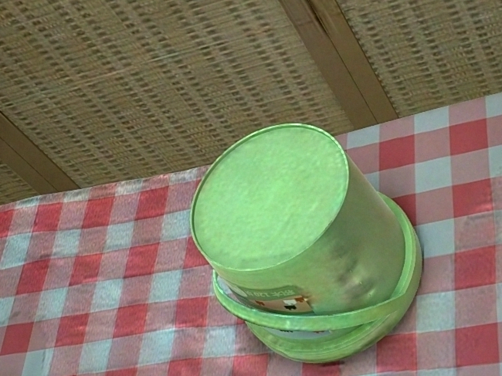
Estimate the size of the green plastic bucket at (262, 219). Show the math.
Physical span ≈ 16.1 cm
Edge pixels: (249, 134), (343, 335)
Apparent span = √((343 - 249)² + (335 - 134)²) = 222 px
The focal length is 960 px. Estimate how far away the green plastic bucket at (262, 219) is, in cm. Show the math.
Distance from the camera = focal length × physical span / apparent span = 960 × 16.1 / 222 = 69.6 cm
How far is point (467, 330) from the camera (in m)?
0.679
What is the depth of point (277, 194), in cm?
66.3
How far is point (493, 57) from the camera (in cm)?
118.6
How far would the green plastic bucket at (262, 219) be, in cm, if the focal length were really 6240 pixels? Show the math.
Distance from the camera = focal length × physical span / apparent span = 6240 × 16.1 / 222 = 452.5 cm
